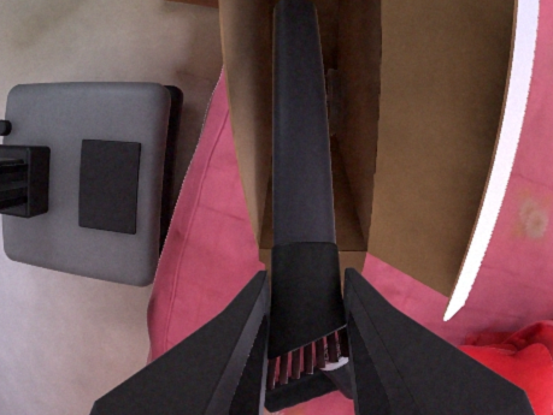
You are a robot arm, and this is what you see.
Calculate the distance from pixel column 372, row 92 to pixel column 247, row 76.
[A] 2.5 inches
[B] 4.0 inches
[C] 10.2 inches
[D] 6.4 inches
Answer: [A]
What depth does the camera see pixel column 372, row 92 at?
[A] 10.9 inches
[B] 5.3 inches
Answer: [B]
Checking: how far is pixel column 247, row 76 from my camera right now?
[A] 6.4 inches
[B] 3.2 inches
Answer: [A]
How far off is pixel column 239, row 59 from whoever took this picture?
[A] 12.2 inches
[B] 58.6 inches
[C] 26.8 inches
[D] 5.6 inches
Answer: [D]
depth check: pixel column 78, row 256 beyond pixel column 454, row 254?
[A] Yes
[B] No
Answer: [A]
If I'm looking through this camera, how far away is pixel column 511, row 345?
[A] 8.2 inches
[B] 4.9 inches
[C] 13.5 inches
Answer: [C]
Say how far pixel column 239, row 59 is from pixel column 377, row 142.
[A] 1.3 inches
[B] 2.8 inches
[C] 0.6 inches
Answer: [B]
